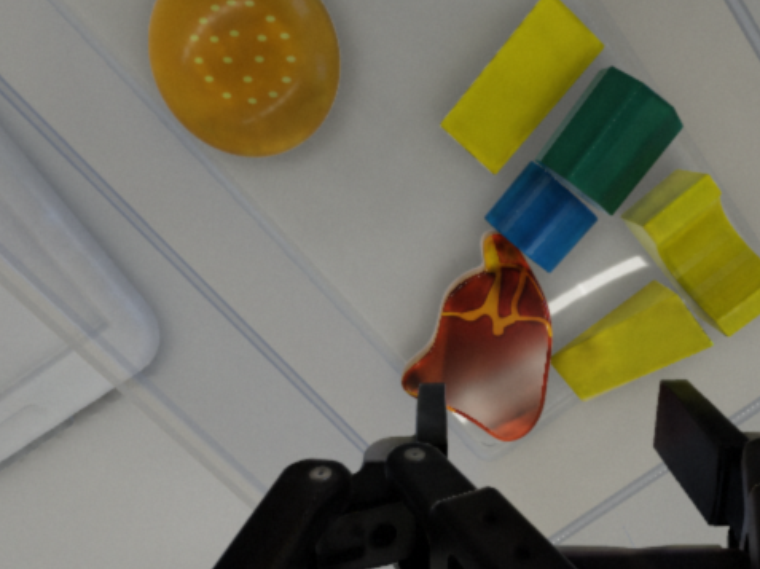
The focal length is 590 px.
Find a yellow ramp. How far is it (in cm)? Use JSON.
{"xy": [644, 332], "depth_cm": 24.5}
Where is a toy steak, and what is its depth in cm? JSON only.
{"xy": [483, 376], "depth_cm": 25.7}
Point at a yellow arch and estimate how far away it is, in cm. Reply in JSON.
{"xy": [703, 244], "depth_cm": 23.4}
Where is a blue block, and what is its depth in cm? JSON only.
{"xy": [529, 200], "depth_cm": 23.1}
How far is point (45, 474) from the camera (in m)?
0.29
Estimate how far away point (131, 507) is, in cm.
29.7
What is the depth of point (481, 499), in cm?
9.6
